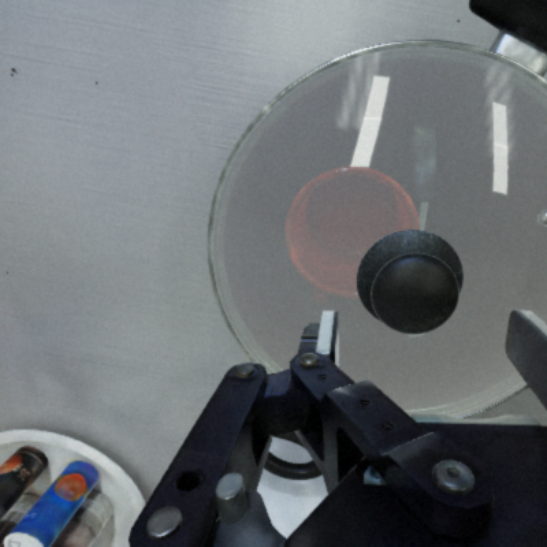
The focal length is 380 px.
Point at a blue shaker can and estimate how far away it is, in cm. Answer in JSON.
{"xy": [77, 487], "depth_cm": 43.0}
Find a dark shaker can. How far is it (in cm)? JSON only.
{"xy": [12, 475], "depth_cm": 41.9}
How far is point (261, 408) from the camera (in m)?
0.11
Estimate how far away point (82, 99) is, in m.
0.32
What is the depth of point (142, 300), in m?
0.38
